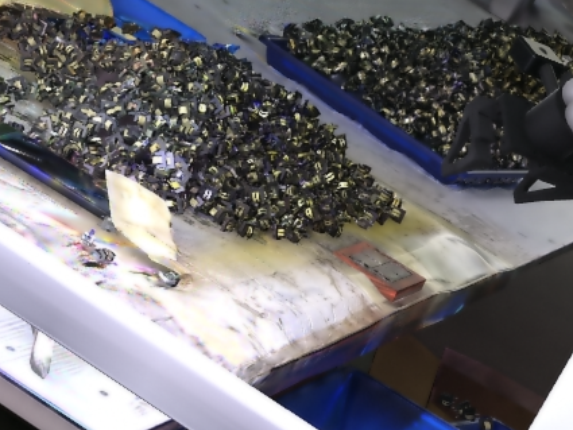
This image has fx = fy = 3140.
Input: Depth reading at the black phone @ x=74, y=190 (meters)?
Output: 2.87 m.
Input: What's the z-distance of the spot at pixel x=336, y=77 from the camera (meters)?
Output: 3.79 m.
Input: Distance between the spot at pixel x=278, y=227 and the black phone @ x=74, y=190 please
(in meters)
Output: 0.28 m.
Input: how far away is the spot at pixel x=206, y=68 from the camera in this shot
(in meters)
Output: 3.24 m.
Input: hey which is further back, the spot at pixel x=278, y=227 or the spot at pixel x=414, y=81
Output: The spot at pixel x=414, y=81.
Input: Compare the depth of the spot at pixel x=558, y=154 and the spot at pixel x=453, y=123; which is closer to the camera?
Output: The spot at pixel x=558, y=154.
